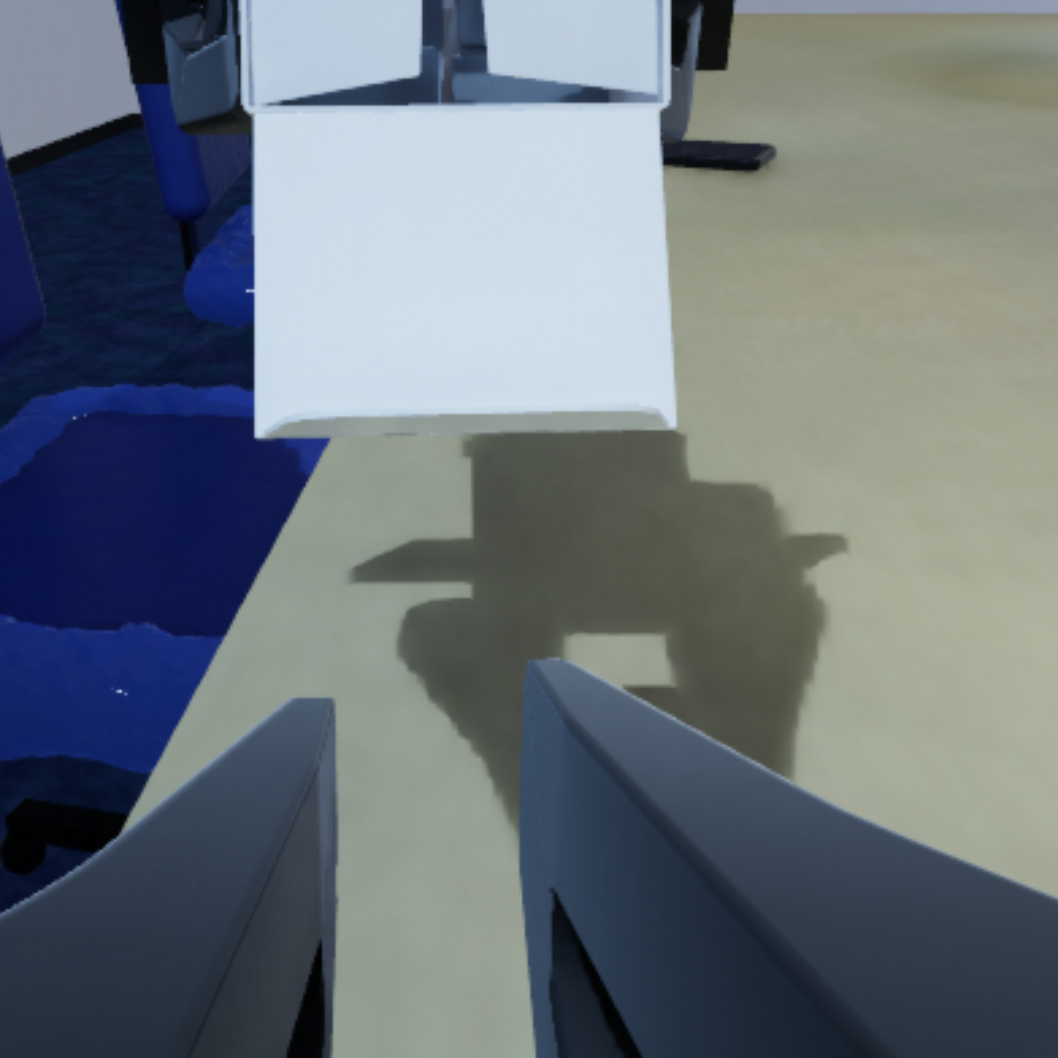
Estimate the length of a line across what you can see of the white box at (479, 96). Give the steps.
Physical size ~ 3.1 cm
Endpoints: (240, 102), (671, 92)
Apparent size = sqrt((671 - 240)**2 + (102 - 92)**2) = 431 px
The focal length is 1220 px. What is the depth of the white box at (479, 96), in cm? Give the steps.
Depth = focal length * physical size / apparent size = 1220 * 3.1 / 431 = 8.8 cm
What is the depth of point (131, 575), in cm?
91.2
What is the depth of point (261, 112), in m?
0.09
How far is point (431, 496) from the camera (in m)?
0.35
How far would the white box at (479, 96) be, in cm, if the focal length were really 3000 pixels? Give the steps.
Depth = focal length * physical size / apparent size = 3000 * 3.1 / 431 = 21.6 cm
